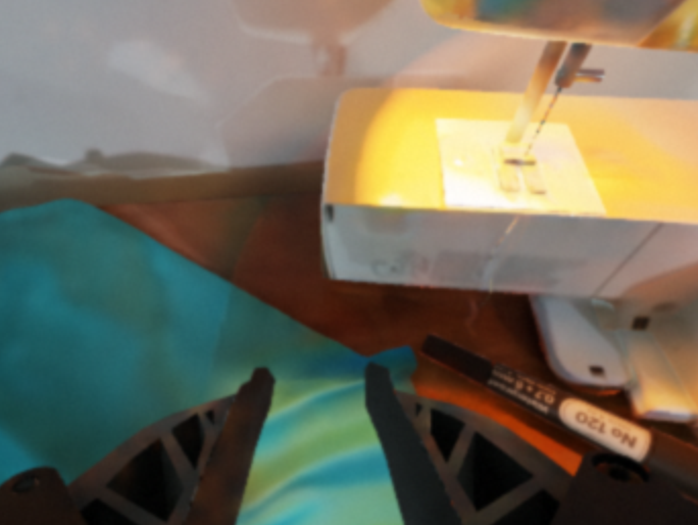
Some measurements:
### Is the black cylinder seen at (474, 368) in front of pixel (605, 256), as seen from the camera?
no

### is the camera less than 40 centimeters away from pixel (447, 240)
yes

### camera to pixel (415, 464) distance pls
7.8 centimeters

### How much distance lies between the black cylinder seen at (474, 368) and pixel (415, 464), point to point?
14.0 centimeters

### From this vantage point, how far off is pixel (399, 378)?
21.0 centimeters

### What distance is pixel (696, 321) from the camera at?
20.3 centimeters

